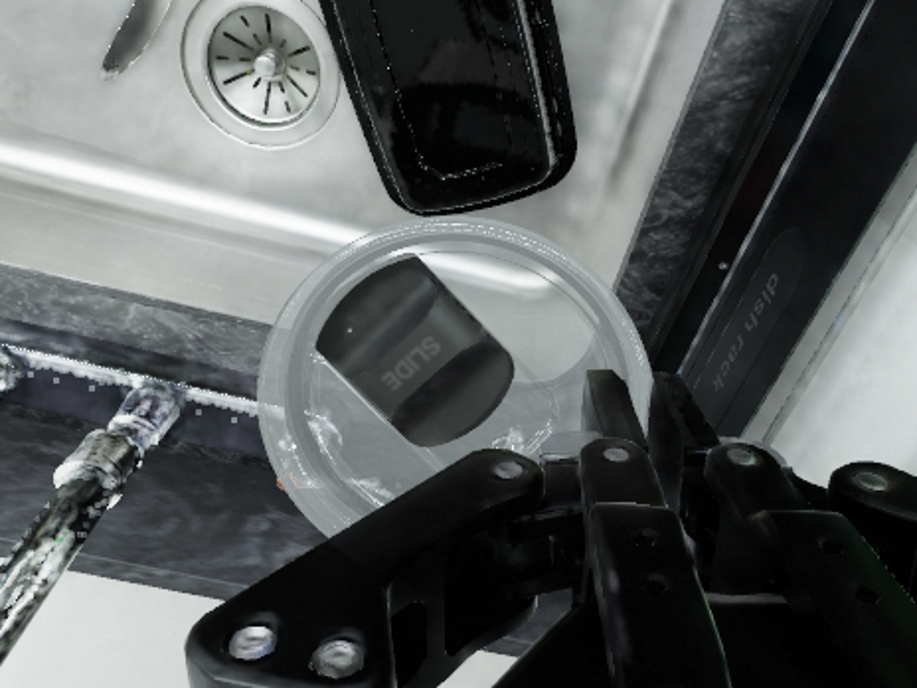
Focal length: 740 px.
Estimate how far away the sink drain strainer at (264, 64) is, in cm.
51.7
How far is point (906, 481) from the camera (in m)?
0.117
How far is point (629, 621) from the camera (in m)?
0.080
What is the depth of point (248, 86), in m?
0.564
